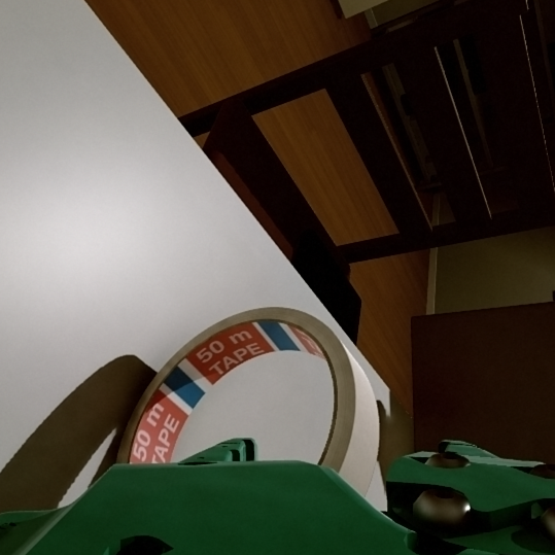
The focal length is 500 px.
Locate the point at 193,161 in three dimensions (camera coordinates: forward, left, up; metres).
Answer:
(0.247, 0.041, 0.057)

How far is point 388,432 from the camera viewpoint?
0.412 m

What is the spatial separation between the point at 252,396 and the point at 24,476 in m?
0.122

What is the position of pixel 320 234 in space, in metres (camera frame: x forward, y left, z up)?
(0.968, -0.084, 0.084)

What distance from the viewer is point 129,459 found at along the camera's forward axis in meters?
0.176

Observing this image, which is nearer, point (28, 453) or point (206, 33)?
point (28, 453)

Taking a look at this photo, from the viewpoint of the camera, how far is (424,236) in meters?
0.977

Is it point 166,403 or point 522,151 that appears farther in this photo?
point 522,151

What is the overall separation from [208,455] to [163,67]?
4.670ft

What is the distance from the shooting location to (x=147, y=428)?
18.8cm

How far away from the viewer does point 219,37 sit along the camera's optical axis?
162.7cm

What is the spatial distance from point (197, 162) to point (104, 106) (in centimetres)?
5.6

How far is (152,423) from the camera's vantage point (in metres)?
0.190

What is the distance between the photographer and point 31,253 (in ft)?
0.548

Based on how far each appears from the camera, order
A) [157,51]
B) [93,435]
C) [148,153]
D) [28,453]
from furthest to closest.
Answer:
[157,51] → [148,153] → [93,435] → [28,453]

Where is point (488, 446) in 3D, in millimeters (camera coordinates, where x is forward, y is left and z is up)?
(428, -181, -144)

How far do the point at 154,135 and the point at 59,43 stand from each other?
5.2cm

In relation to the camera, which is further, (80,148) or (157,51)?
(157,51)

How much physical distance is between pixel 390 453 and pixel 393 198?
59.5 cm

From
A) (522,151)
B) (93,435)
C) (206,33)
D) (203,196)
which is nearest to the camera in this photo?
(93,435)

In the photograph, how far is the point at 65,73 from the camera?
0.622ft

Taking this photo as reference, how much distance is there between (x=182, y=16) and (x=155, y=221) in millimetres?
1472

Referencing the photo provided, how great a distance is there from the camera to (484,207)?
2.913 ft
